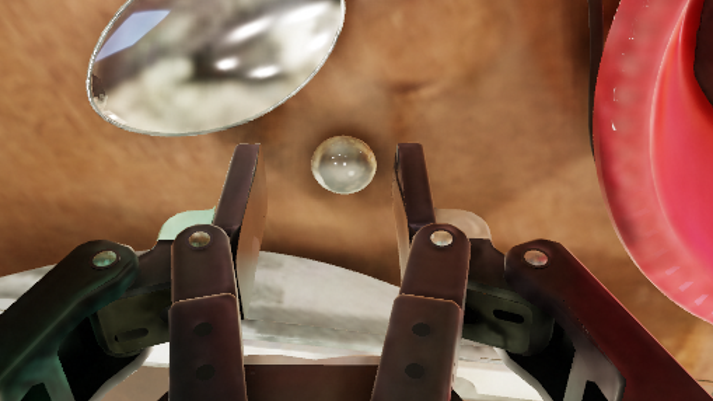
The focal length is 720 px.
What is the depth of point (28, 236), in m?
0.227
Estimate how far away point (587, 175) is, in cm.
21.5
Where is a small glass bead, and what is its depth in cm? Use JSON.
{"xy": [341, 160], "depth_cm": 20.3}
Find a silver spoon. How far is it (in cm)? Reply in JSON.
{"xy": [234, 60], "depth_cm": 19.0}
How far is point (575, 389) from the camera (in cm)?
13.4
